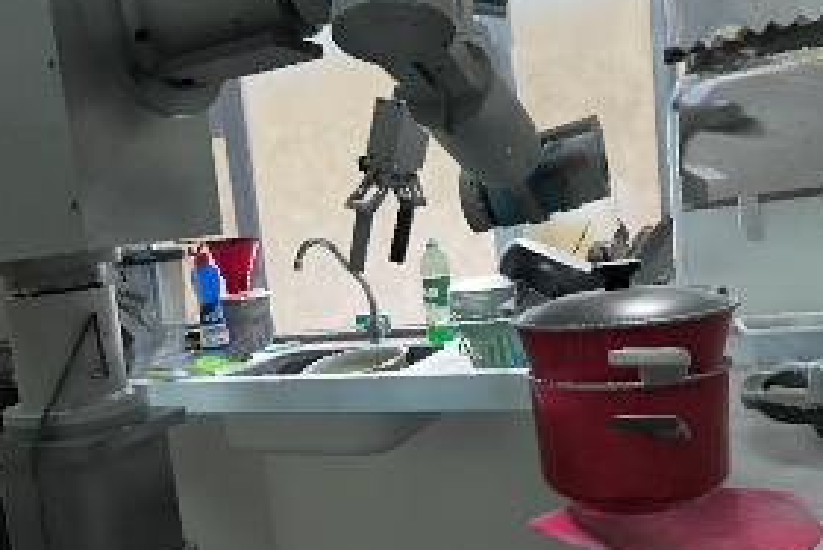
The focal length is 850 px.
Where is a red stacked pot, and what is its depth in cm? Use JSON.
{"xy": [668, 448], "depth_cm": 66.3}
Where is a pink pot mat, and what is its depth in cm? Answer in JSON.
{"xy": [698, 536], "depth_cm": 63.7}
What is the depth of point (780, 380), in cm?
94.7
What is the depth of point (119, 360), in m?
0.80
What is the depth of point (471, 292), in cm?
142.6
